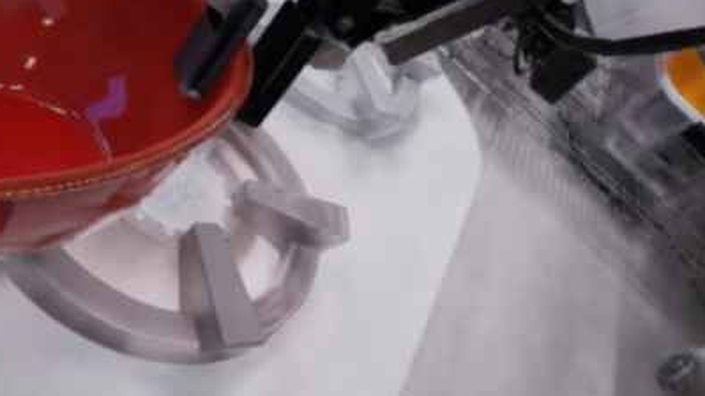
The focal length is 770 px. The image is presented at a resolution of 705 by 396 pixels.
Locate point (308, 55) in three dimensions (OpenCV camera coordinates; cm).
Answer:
(-1.2, -4.2, 23.1)

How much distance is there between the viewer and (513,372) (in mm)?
1092

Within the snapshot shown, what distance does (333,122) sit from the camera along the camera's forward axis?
0.39 meters

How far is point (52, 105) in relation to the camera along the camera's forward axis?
270mm

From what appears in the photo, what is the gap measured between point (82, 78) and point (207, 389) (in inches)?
4.48

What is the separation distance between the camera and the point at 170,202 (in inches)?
11.25

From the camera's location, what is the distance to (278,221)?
0.31m

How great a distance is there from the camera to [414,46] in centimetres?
23.2

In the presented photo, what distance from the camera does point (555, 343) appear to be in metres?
1.20

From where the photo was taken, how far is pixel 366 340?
0.33m

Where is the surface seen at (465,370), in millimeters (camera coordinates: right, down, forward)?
(155, 235, 1032)

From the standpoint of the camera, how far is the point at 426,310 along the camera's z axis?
1.178ft

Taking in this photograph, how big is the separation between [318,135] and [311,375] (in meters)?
0.13

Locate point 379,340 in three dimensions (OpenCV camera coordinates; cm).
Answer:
(1.2, 6.1, 32.9)

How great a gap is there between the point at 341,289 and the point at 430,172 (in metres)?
0.12
